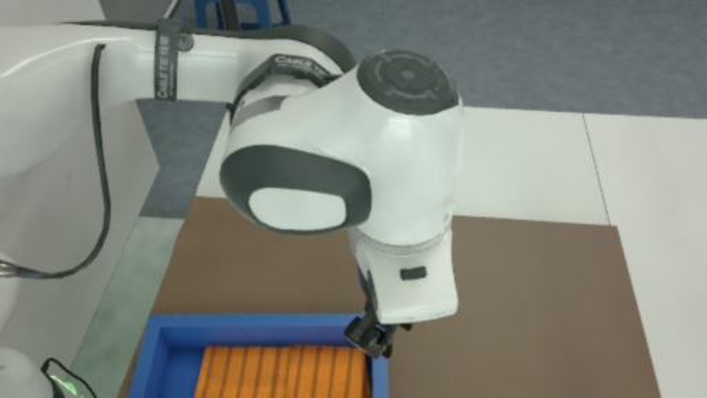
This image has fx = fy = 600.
farther target (the spot at (224, 223), the tub near (169, 351)): spot at (224, 223)
more distant of the spot at (102, 389) / the spot at (372, 261): spot at (102, 389)
distance the spot at (102, 389) to the tub near (169, 351) (mm): 921
farther of the spot at (287, 376) and the spot at (145, 278): spot at (145, 278)
depth to the spot at (688, 145) (mm): 1266
the spot at (698, 271) distance to camera (mm): 1055
